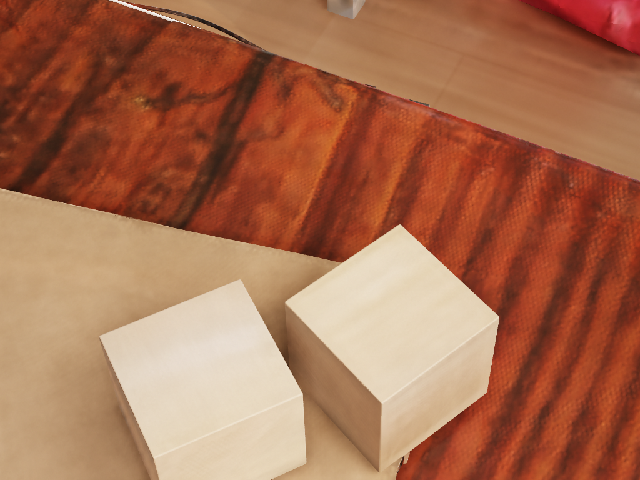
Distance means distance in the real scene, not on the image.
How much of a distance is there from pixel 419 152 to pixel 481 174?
1.30 inches

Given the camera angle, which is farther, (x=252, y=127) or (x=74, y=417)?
(x=252, y=127)

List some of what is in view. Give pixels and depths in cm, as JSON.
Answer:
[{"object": "wooden block", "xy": [173, 380], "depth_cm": 48.7}]

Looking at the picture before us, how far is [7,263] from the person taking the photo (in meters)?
0.59

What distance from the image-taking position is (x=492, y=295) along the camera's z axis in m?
0.59

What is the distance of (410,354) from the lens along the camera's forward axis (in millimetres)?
492

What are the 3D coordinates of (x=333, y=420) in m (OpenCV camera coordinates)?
(0.006, 0.075, 0.537)

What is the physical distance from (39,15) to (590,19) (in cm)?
114.5

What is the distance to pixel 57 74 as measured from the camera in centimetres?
67.5

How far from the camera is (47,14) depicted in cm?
70.1

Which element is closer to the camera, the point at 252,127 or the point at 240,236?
the point at 240,236

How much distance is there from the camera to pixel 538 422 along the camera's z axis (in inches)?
21.58

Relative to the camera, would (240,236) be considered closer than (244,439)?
No

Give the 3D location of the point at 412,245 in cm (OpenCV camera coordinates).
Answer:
(3.8, 0.2, 52.2)

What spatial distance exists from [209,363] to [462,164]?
0.20 m

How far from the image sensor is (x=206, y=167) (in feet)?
2.09

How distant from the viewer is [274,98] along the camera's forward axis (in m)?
0.66

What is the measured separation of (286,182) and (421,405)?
0.16m
